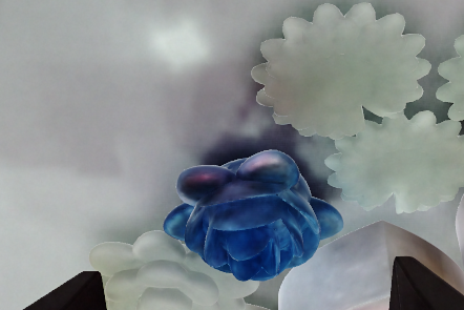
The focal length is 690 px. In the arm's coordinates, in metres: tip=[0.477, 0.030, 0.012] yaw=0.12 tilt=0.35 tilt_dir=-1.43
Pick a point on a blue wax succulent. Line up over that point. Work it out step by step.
Blue wax succulent: pixel (255, 229)
Spot straight below the gripper: (249, 225)
Gap right in the picture ≈ 0.002 m
Gap up in the picture ≈ -0.003 m
Picture right, in the arm's axes = (cos(yaw), sin(yaw)) = (cos(0.12), sin(0.12)) = (0.993, 0.120)
Picture up, in the arm's axes = (-sin(yaw), cos(yaw)) = (-0.120, 0.993)
Move = gap right × picture right + gap up × picture up = 0.002 × (0.993, 0.120) + (-0.003) × (-0.120, 0.993) = (0.002, -0.003) m
New position = tip + move = (0.477, 0.030) + (0.002, -0.003) = (0.479, 0.027) m
Distance to move = √(0.002² + (-0.003)²) = 0.004 m
Lined up to begin with (within 0.02 m)? 0.004 < 0.02, so yes
